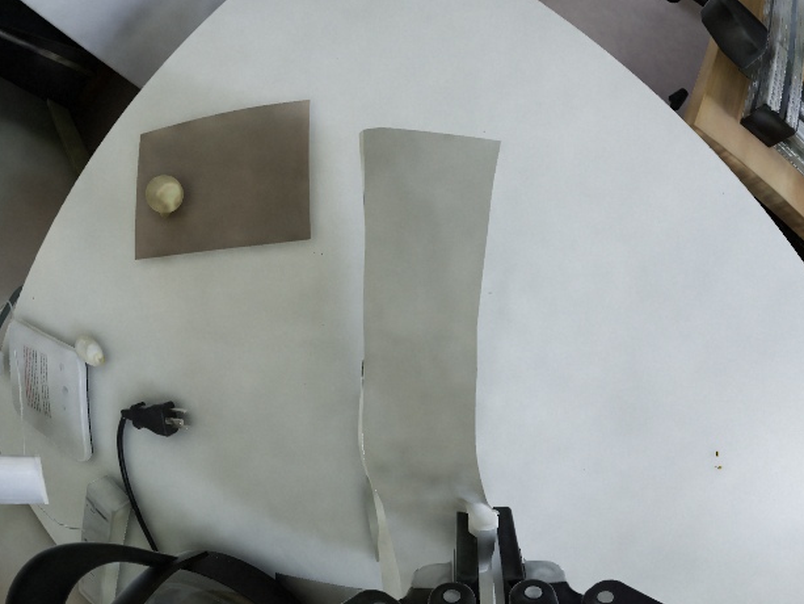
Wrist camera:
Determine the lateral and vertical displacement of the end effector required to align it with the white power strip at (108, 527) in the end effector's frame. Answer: 31.6 cm to the left / 15.0 cm down
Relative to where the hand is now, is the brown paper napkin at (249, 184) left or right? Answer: left
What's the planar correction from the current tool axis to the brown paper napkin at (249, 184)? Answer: 15.7 cm to the left / 14.0 cm up
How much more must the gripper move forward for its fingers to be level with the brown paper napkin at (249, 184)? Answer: 14.7 cm
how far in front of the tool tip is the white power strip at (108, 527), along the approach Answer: 7.1 cm
